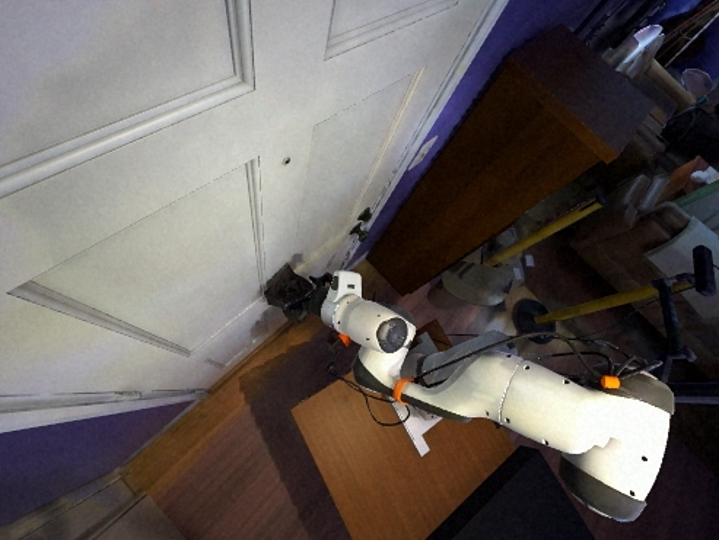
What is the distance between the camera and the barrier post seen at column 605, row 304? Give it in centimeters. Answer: 186.7 cm
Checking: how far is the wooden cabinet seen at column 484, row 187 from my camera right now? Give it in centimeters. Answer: 117.1 cm
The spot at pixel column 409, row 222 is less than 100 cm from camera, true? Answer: no
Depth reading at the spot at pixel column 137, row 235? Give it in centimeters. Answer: 35.9 cm
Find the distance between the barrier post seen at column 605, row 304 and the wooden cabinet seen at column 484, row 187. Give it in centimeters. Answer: 134.9 cm
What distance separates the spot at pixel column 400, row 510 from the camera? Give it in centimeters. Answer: 96.0 cm
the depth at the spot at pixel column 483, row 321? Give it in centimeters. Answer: 227.3 cm
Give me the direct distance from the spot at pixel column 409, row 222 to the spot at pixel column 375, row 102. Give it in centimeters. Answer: 109.3 cm
